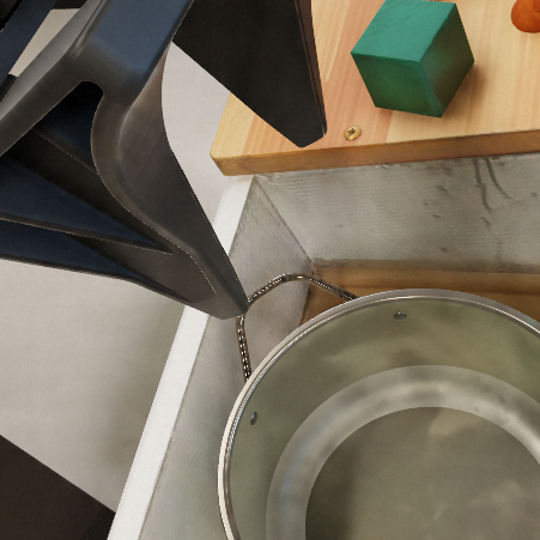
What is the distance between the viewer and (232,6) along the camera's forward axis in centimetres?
22.4

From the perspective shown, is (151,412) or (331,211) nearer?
(151,412)

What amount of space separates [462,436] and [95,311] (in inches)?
34.68

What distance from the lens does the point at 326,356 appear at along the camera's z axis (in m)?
0.35

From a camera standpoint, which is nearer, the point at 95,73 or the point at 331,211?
the point at 95,73

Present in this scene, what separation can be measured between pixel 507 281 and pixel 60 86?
11.65 inches

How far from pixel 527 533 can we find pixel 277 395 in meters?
0.10

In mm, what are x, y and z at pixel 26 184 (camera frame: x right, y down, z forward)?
(-50, -17, 189)

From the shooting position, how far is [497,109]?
32.6 cm

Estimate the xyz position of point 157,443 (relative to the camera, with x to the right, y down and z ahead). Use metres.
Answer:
(-0.039, 0.060, 0.322)

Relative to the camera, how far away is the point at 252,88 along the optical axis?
247 mm

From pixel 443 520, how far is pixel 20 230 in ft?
0.69

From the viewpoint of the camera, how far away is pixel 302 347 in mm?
341

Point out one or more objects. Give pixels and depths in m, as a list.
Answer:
- green cube block (394, 46): 0.321 m
- silver metal pot (363, 451): 0.371 m

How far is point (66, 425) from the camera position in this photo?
110.5 cm

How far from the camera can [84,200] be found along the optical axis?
0.20 metres

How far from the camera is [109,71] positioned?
0.12m

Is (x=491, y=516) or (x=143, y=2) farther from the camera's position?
(x=491, y=516)
